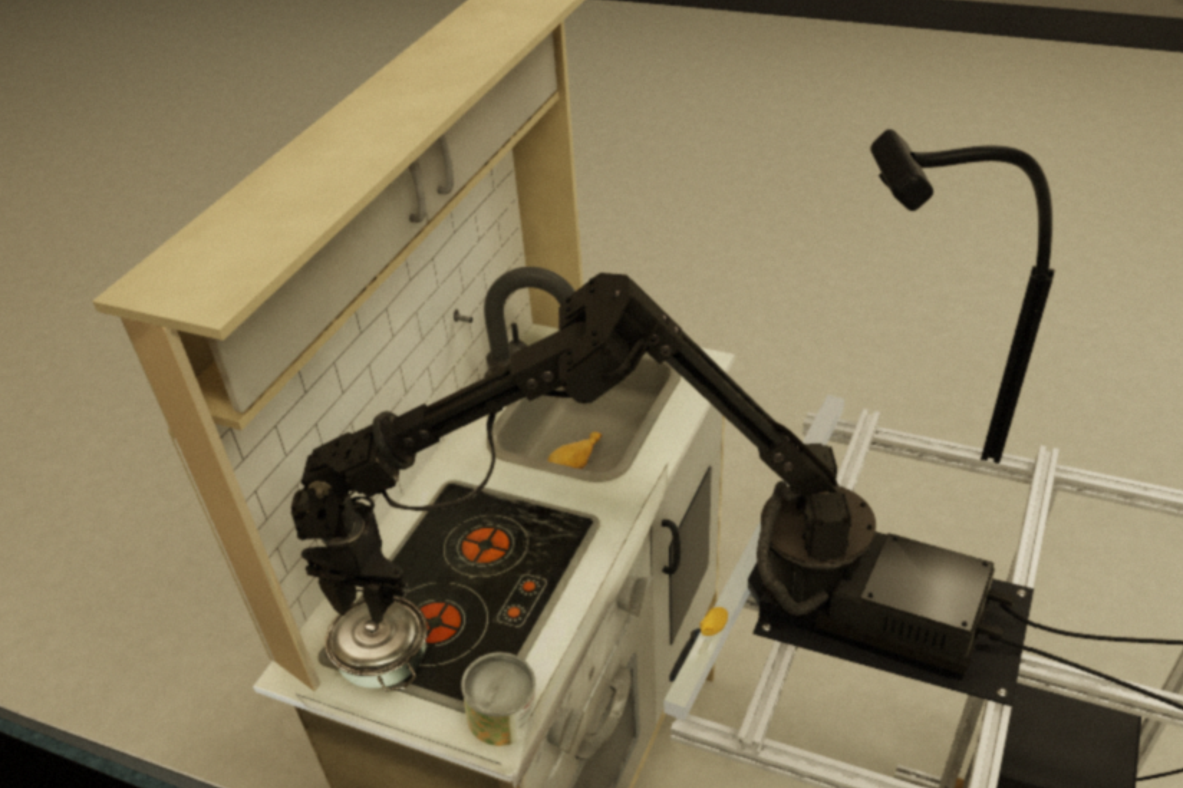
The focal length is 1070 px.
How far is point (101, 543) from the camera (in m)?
2.182
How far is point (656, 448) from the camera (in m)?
1.254
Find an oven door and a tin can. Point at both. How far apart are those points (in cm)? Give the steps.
Oven door: pixel (628, 716), depth ≈ 133.9 cm
Tin can: pixel (491, 696), depth ≈ 96.4 cm
Offset across the image ≈ 16.1 cm
Depth offset = 133.9 − 96.4 = 37.5 cm
Total distance = √(offset across the image² + depth offset²) = √(16.1² + 37.5²) = 40.8 cm
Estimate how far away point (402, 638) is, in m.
1.027
